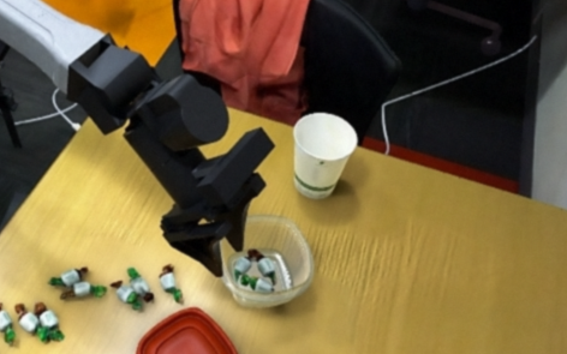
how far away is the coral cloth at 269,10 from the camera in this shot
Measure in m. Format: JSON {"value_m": 1.181}
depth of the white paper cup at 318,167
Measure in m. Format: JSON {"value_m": 0.911}
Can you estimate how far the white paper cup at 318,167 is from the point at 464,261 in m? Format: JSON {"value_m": 0.236}
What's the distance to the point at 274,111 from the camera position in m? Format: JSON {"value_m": 1.340}
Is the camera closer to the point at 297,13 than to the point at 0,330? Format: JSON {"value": false}
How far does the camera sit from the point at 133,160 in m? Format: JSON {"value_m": 0.982}
